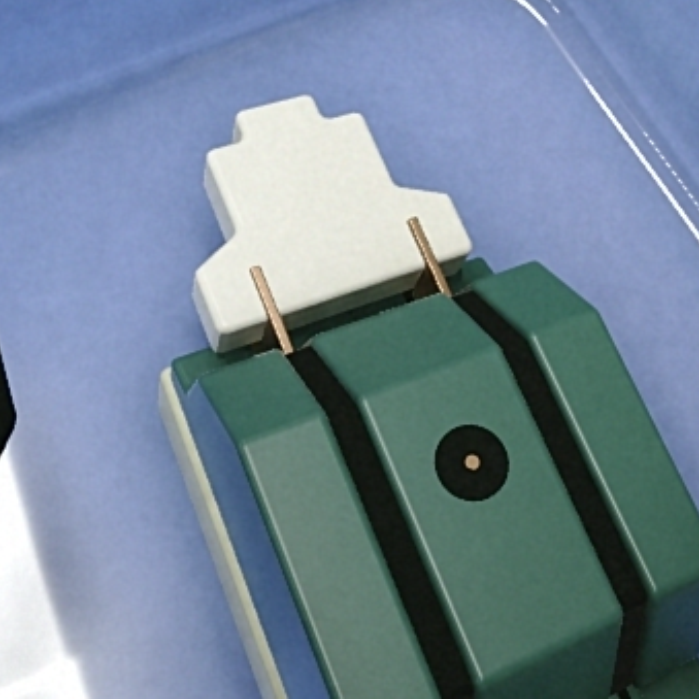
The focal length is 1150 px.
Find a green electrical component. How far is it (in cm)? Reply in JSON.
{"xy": [444, 535], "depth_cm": 10.9}
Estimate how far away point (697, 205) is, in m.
0.184
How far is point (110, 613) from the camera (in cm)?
13.6
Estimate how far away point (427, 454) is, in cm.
11.2
